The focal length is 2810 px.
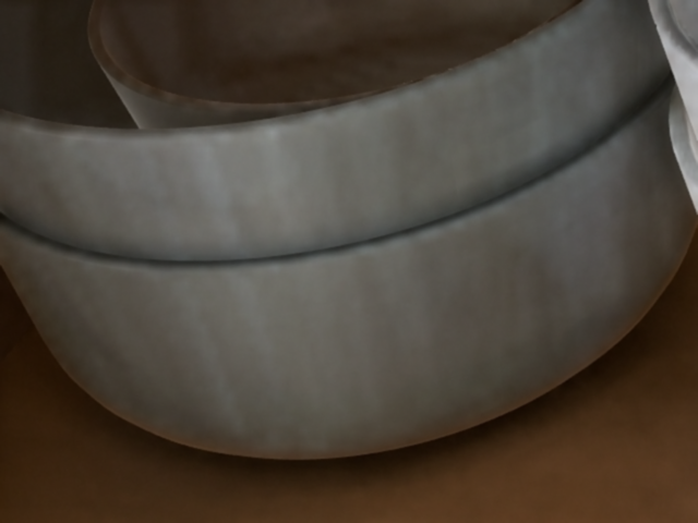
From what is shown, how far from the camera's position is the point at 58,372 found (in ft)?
2.250

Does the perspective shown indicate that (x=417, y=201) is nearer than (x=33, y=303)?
Yes

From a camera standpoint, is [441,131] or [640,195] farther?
[640,195]

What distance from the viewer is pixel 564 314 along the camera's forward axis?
60.2cm

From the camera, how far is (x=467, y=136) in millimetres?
564

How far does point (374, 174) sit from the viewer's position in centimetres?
56.3

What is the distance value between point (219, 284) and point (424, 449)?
0.246ft

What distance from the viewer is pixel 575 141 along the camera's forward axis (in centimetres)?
58.3

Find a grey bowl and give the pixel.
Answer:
(314, 364)

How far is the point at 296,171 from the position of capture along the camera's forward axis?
0.560 meters

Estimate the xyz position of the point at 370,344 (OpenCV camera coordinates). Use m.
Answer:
(0.004, 0.017, 0.587)

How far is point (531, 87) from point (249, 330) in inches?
3.09

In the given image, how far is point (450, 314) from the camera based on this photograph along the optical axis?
0.586m

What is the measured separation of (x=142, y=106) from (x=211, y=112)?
2.4cm

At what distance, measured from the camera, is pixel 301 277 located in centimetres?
57.4

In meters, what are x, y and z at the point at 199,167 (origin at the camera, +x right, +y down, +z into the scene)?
(-0.030, -0.019, 0.561)

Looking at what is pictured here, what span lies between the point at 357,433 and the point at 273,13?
13.3 cm
